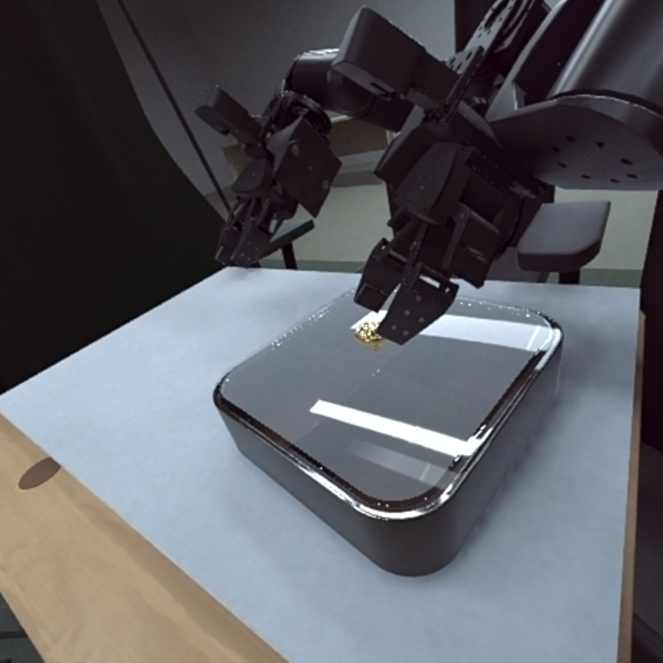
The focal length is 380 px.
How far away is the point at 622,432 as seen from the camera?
30.7 cm

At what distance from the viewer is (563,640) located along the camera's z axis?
0.683 feet

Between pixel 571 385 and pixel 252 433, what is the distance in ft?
0.983

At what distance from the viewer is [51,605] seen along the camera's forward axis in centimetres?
31.2

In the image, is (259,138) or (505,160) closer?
(505,160)

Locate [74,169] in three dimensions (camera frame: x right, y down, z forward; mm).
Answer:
(-1052, -664, 1562)

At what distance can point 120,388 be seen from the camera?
0.547m

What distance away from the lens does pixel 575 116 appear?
177 mm

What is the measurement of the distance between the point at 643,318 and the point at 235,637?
525 mm

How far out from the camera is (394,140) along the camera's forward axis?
13.22 inches

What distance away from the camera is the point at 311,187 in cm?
50.0

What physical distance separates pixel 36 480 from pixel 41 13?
1.793 metres

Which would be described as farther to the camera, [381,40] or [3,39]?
[3,39]

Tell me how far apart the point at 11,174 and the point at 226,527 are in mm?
1679

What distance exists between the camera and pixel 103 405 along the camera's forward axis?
20.46 inches

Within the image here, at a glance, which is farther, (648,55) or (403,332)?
(403,332)

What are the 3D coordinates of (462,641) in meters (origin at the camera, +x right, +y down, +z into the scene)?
(0.075, 0.177, 0.217)
